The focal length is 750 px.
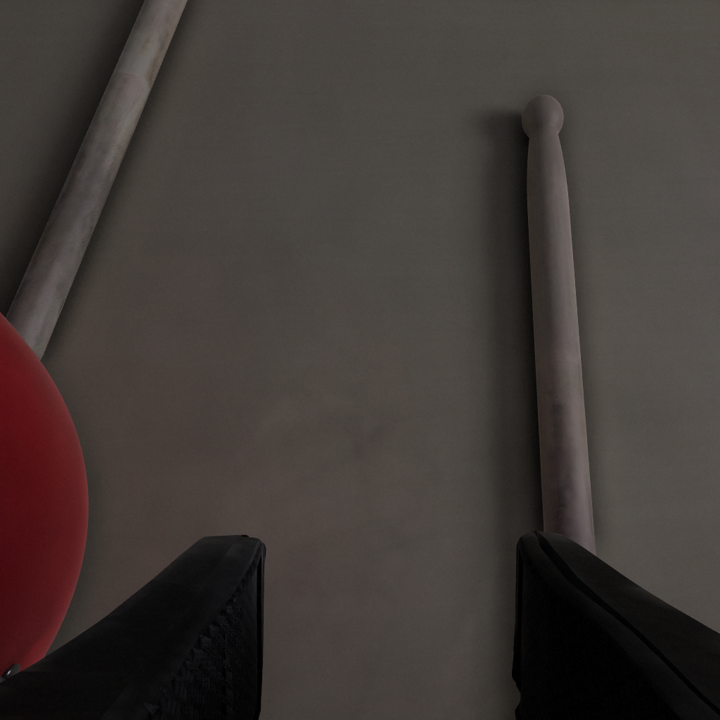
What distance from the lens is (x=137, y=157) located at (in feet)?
0.894

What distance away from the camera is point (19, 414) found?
15.0 centimetres

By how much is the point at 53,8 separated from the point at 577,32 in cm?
21.4

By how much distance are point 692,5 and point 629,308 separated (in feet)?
0.515

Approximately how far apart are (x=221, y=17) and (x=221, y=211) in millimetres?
92

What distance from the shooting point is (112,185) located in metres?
0.267

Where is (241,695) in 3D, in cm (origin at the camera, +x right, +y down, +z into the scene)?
(-1.4, 4.0, 8.8)

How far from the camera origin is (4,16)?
29.4 cm

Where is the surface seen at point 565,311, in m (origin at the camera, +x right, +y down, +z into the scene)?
(0.067, -0.016, 0.243)

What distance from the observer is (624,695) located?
0.063m

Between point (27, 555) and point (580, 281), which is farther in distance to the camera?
point (580, 281)

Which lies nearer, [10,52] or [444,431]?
[444,431]

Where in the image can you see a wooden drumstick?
(569, 444)

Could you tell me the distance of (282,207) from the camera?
0.881ft

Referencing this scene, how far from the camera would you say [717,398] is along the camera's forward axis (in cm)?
25.2

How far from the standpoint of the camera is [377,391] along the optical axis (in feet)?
0.800

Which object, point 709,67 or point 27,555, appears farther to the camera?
point 709,67

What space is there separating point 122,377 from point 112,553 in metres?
0.055
